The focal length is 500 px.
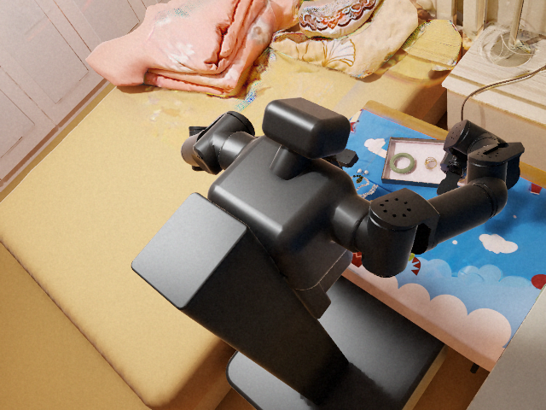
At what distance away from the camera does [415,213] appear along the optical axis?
2.803 feet

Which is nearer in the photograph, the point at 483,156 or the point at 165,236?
the point at 165,236

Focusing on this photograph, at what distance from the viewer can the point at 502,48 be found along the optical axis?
6.501ft

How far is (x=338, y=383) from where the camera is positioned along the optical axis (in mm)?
1659

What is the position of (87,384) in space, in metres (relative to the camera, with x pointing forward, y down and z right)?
(2.292, 0.824, -0.851)

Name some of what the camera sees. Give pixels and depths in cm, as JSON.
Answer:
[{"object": "green jade bangle", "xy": [392, 161], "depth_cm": 171.6}]

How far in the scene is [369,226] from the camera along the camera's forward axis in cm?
87.4

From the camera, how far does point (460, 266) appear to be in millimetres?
1490

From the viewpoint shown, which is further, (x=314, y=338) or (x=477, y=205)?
(x=314, y=338)

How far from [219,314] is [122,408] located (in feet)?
5.145

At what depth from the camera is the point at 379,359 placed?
165.9 cm

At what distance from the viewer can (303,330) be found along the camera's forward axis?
1.235 m

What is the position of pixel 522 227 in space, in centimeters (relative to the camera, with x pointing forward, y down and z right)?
(149.1, 6.7, 74.4)

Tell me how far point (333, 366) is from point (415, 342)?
0.295m

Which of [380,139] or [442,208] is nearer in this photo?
[442,208]

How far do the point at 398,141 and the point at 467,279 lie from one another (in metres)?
0.546

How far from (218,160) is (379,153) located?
82.4 centimetres

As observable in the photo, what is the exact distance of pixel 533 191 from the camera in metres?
1.535
